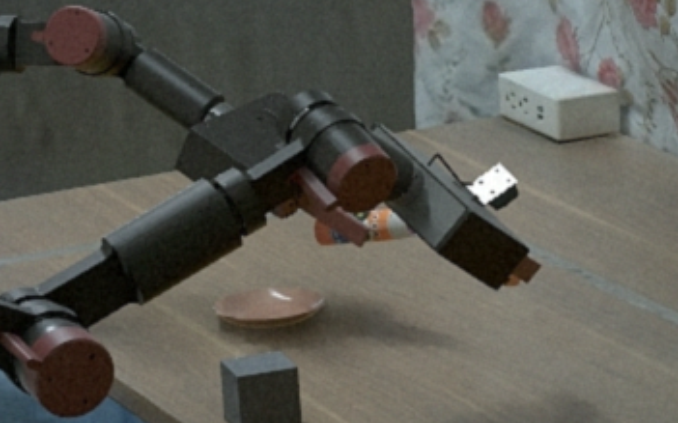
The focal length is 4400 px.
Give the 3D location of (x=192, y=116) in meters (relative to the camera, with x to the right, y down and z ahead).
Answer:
(-0.129, -0.083, 3.865)

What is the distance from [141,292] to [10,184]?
2455mm

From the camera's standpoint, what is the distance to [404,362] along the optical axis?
3755 mm

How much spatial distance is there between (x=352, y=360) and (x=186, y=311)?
0.234 metres

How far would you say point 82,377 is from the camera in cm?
322.2

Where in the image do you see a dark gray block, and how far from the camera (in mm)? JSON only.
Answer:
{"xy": [259, 400], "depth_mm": 3579}

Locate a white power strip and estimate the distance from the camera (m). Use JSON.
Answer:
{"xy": [566, 105], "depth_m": 4.428}

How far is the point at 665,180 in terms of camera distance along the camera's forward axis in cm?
427.6

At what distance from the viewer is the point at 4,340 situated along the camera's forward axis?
3233 millimetres

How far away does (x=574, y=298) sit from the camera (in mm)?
3906

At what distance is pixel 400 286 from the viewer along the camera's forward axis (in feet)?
13.055

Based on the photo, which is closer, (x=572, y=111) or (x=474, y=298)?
(x=474, y=298)

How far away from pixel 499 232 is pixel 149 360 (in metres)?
0.456

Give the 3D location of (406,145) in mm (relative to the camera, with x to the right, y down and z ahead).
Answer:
(54, -53, 3538)

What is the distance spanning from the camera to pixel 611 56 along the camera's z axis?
446.7 centimetres

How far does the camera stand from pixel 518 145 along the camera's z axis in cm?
444.6

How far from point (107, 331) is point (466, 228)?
0.554m
